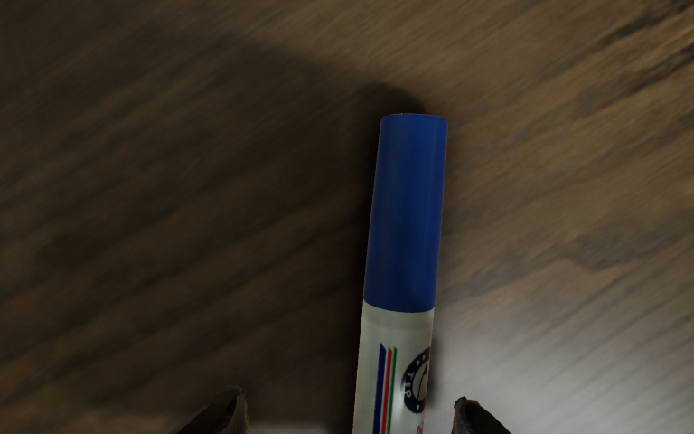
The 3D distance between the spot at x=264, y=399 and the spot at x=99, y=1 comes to 4 inches.
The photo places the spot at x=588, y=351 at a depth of 4 inches.
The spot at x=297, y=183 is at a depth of 4 inches.
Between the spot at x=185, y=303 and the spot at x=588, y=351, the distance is 4 inches.
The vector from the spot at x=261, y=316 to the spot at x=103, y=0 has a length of 3 inches.
